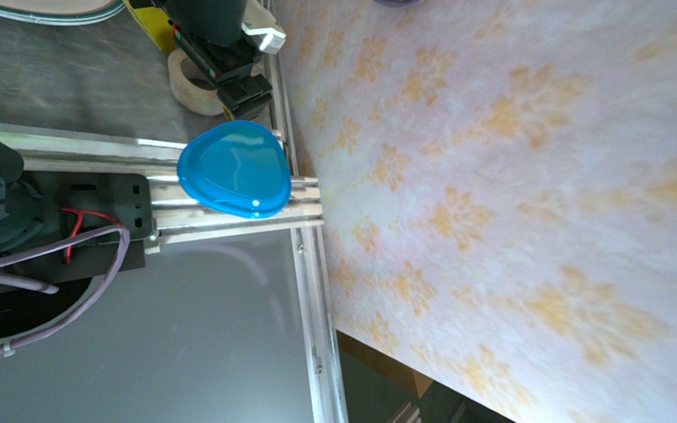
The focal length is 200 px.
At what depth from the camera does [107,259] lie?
19.3 centimetres

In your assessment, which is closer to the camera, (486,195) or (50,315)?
(486,195)

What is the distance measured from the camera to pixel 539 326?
14.4cm

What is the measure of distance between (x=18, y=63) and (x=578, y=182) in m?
0.47

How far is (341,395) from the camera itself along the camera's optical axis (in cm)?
32.4

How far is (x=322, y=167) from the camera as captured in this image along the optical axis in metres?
0.35

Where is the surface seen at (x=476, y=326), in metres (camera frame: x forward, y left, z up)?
(0.177, -0.123, -0.103)

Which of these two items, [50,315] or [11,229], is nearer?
[11,229]

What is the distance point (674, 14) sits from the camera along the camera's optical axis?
3.83 inches

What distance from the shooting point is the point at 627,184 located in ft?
0.36

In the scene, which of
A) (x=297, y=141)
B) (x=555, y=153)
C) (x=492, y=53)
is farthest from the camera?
(x=297, y=141)

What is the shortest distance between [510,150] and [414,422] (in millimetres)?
556

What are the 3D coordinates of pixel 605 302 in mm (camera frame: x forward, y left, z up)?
(120, -161, -55)

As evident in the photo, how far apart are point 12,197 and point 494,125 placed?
14.33 inches

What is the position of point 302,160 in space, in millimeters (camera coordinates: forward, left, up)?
(408, 74, 104)

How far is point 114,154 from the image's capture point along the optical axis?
0.23 metres

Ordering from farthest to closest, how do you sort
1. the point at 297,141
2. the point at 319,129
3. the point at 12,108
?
1. the point at 297,141
2. the point at 319,129
3. the point at 12,108

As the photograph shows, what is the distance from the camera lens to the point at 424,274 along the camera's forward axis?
213 millimetres

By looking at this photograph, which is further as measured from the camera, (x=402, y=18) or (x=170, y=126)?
(x=170, y=126)

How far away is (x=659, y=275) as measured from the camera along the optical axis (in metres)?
0.10

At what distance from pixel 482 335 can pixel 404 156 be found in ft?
0.60

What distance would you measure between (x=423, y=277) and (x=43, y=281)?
0.34m

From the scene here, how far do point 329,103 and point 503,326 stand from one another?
0.35m
